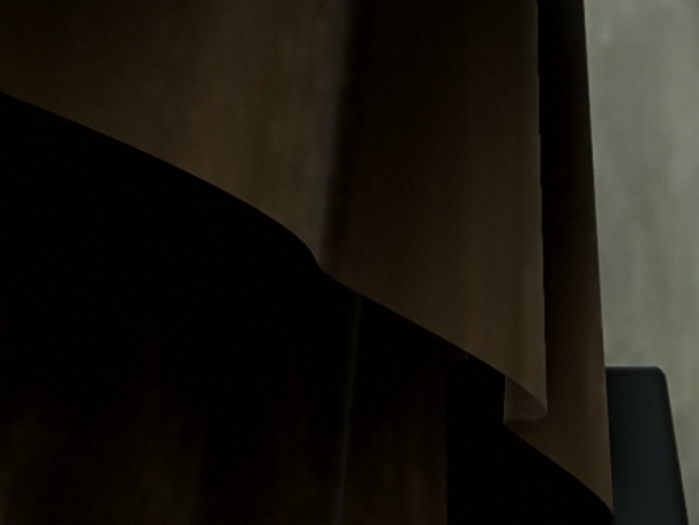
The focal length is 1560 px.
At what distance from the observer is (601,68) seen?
0.277 metres

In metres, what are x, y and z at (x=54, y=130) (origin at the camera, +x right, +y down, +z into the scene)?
(-0.029, -0.013, 0.156)

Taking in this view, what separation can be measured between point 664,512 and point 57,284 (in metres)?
0.083

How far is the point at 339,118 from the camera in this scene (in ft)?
0.209

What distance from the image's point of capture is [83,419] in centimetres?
14.7

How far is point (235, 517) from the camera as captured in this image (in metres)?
0.137

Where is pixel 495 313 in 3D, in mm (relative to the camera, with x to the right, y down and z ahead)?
(6, 2, 65)

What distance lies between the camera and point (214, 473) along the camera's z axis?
0.138 metres

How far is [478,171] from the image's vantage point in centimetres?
6.7

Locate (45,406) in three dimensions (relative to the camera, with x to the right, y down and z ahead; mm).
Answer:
(-28, 13, 148)

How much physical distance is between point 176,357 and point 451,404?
0.204ft

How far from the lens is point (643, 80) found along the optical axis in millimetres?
276

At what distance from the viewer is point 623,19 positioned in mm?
283

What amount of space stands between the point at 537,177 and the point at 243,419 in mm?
72

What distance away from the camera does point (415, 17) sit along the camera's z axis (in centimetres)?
6.9

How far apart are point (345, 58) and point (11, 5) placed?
1.6 centimetres

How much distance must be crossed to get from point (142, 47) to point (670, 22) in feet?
0.796

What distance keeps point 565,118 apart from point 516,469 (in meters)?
0.020
